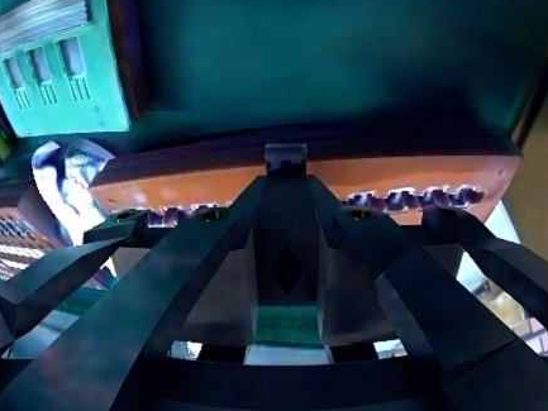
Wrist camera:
Input: Which one, up or down in the camera frame, makes the tool point straight at the green board at 90,96?
Output: It's up.
Input: How much should the claw move across and up or down to aim at the black tray at 1,139? Round it.
Output: 0.27 meters left and 0.05 meters up in the gripper's own frame.
Input: Along the line the hand is pointing, how far ahead of the fingertips does the black tray at 1,139 lie? Round it.
Output: About 0.05 meters, forward only.
